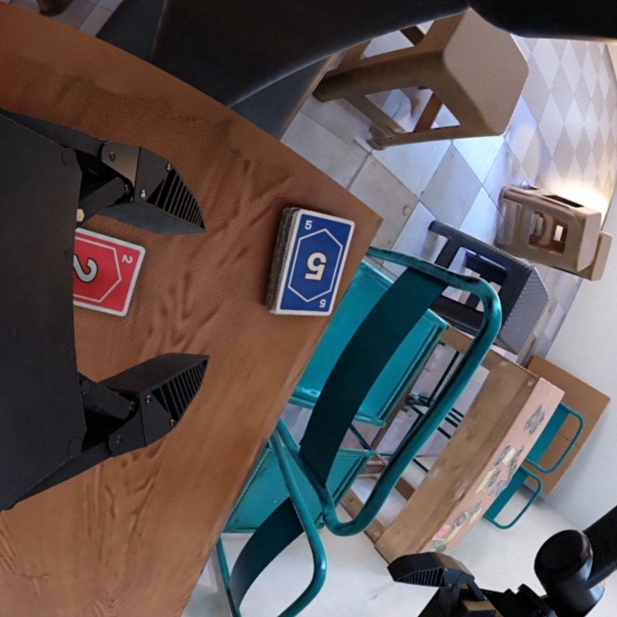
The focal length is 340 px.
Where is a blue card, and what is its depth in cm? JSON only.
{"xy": [323, 250], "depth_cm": 26.8}
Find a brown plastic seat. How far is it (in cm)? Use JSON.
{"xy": [537, 251], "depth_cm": 144.7}
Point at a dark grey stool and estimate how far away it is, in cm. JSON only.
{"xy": [516, 304], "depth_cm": 103.0}
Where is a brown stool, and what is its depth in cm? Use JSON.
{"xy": [480, 73], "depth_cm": 55.1}
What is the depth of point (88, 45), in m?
0.120
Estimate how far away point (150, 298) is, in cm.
22.8
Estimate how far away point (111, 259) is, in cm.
19.8
